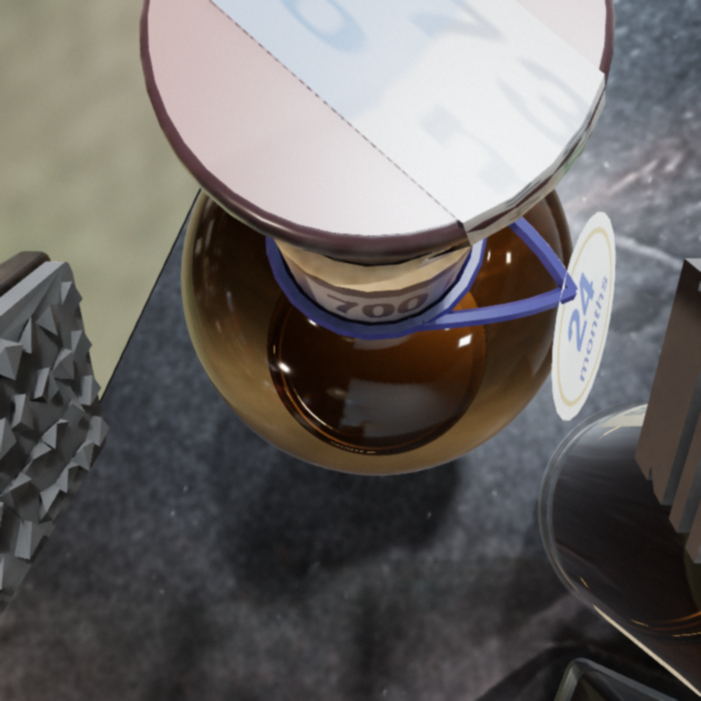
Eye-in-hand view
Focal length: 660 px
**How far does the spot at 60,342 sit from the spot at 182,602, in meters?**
0.252 meters

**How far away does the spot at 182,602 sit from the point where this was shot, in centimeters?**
That's 28.6 centimeters.

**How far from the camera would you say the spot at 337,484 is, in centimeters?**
Looks like 29.0 centimeters.

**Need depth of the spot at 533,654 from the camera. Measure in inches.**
The depth is 10.9 inches.

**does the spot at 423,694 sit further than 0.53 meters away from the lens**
no

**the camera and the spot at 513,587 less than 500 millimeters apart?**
yes

